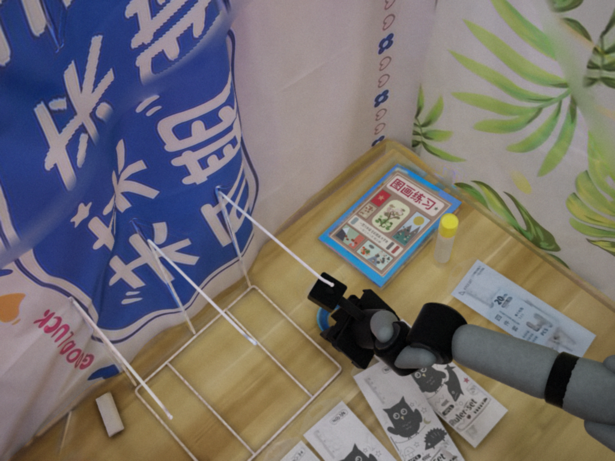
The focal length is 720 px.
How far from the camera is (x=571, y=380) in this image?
0.82 meters

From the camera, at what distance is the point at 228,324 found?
1.17m

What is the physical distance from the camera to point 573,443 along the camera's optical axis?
106.1 cm

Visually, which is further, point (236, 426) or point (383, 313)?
point (236, 426)

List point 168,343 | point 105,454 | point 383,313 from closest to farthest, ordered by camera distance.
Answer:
point 383,313
point 105,454
point 168,343

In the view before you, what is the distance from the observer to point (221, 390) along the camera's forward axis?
3.657ft

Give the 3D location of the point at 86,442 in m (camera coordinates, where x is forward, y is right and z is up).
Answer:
(1.082, -0.330, -0.316)

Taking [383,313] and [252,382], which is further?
[252,382]

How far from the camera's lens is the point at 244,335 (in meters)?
0.85

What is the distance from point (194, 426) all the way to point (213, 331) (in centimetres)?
15.3

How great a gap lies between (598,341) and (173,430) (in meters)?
0.67

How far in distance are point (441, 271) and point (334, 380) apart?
25.9cm

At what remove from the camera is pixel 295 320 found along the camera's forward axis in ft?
3.83

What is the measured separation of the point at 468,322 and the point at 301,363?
0.27 meters

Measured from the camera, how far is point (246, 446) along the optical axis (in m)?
1.07

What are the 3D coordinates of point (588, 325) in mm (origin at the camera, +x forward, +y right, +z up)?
(1150, 446, -150)

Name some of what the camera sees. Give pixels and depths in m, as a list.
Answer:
- white wire rack (93,326): 0.869 m
- colourful book (382,248): 1.221 m
- white ruler set packet (462,398): 1.093 m
- clear glue bottle (442,242): 1.148 m

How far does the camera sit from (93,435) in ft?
3.56
